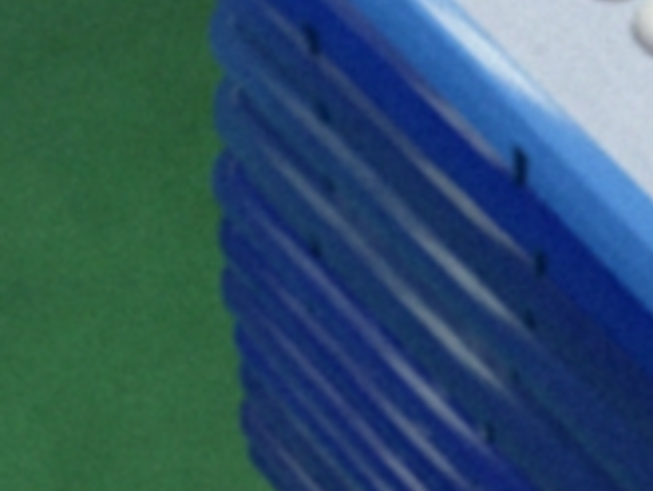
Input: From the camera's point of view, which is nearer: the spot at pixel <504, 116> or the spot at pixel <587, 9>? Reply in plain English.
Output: It looks like the spot at pixel <504, 116> is nearer.
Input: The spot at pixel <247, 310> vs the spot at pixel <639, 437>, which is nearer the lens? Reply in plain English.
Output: The spot at pixel <639, 437>.
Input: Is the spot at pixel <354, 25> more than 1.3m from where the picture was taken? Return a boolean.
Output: False
